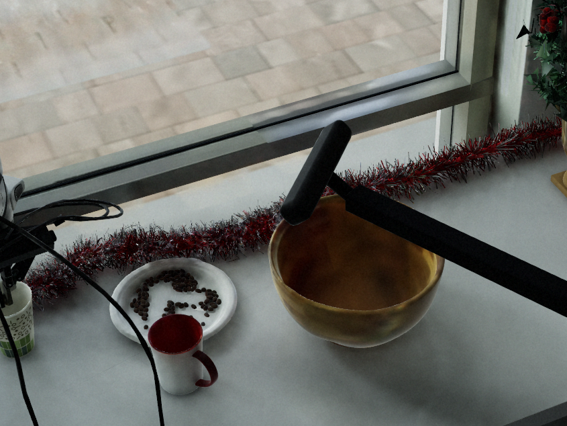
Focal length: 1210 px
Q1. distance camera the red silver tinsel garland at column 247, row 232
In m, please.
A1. 2.24

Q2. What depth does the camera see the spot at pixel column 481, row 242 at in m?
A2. 1.38

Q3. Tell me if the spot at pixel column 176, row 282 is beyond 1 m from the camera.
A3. yes

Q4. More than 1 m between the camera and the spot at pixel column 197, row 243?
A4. yes

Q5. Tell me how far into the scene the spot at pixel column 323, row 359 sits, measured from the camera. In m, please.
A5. 2.04

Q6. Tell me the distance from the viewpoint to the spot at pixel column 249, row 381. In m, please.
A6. 2.01

